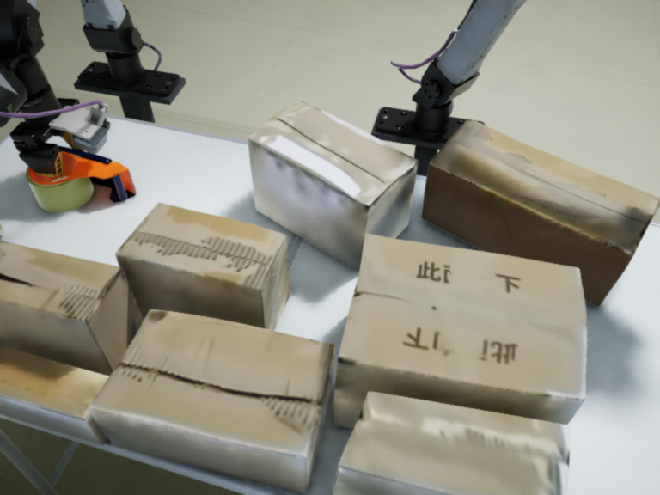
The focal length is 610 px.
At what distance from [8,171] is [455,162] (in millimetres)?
770

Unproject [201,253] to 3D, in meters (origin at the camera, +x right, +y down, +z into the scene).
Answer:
(-0.163, 0.007, 0.772)

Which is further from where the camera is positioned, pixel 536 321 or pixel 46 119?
pixel 46 119

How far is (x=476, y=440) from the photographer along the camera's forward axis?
1.953ft

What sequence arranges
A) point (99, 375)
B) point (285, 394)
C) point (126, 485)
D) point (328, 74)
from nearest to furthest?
point (285, 394) → point (99, 375) → point (126, 485) → point (328, 74)

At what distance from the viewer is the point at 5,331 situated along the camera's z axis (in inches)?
30.08

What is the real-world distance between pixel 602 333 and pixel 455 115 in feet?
5.48

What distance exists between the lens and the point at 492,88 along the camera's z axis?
8.259 ft

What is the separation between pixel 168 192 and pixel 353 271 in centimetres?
35.6

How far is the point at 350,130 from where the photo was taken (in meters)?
0.93

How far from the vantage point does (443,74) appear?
101.2 cm

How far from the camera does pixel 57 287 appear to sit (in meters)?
0.72

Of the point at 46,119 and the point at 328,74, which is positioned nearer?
the point at 46,119

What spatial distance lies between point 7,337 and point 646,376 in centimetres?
83.4

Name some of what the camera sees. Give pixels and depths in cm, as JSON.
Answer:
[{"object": "long brown cardboard box", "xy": [514, 187], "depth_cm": 86.5}]

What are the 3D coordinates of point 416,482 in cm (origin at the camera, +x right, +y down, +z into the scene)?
(8.1, 22.0, 57.1)

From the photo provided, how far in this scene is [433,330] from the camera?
0.67m

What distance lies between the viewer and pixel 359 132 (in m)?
0.93
